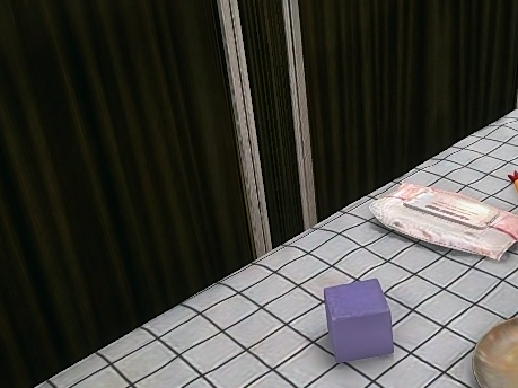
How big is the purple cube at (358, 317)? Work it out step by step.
Physical size: about 6.6 cm
Edges: (352, 283), (366, 358)
Size in pixels = sqrt((366 - 352)^2 + (358 - 283)^2) = 76 px
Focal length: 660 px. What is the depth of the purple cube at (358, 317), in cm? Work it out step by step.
Distance = focal length * physical size / size in pixels = 660 * 6.6 / 76 = 57.3 cm
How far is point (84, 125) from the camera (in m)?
0.771
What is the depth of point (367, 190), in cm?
155.9
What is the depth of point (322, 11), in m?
1.339
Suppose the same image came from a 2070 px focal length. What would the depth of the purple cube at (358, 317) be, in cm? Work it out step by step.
Distance = focal length * physical size / size in pixels = 2070 * 6.6 / 76 = 179.8 cm
